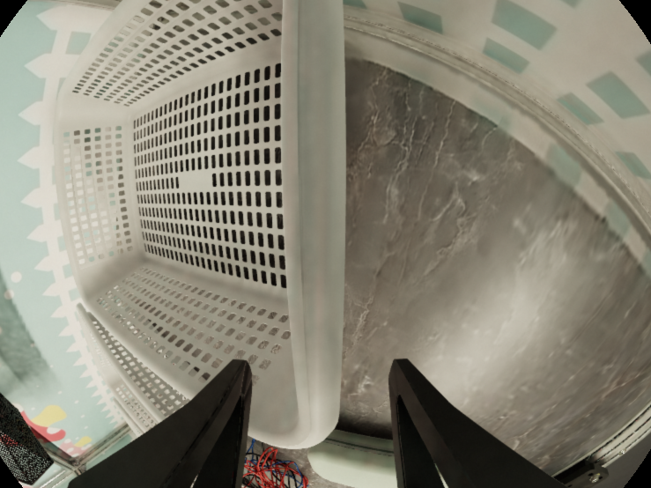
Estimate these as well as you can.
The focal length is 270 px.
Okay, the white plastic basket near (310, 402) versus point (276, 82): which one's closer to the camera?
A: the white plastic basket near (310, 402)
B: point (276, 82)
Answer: A: the white plastic basket near (310, 402)
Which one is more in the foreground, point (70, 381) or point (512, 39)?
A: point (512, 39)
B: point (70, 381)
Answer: A: point (512, 39)
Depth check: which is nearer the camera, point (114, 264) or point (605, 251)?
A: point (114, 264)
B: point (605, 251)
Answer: B: point (605, 251)
